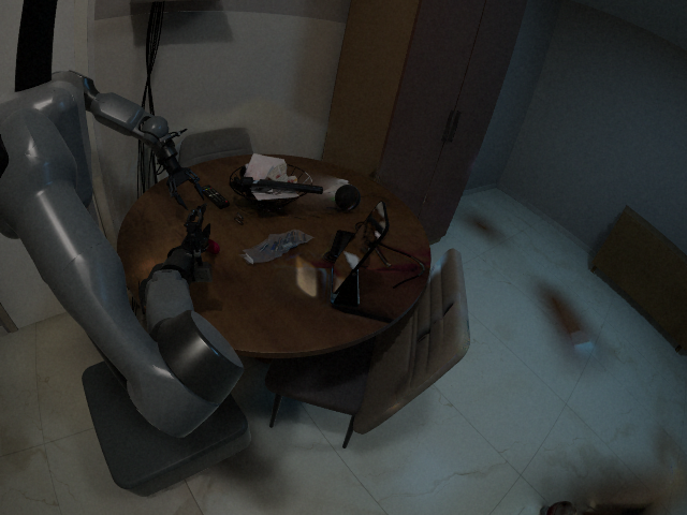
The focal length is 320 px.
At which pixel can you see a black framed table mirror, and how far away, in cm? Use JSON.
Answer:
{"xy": [341, 281], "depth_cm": 82.7}

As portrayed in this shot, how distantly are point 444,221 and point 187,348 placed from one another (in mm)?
2406

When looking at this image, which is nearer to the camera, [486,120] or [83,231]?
[83,231]

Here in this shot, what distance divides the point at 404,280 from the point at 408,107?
942 mm

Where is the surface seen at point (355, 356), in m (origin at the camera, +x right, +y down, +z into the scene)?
(0.044, 0.356, 1.119)

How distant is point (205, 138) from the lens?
1.411 metres

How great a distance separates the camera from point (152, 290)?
448mm

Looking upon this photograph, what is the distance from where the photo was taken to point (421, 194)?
199.8cm

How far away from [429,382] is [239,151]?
4.538 ft

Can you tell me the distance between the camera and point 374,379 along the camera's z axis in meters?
1.004

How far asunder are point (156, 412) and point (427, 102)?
5.546ft

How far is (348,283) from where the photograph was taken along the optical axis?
31.80 inches

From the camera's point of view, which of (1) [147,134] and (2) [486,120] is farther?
(2) [486,120]

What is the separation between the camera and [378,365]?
3.398 feet

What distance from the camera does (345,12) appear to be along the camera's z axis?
140.5 centimetres

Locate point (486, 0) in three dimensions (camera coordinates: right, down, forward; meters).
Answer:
(0.775, -1.390, 1.230)

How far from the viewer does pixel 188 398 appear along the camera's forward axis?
25.3 centimetres

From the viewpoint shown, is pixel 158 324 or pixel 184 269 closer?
pixel 158 324
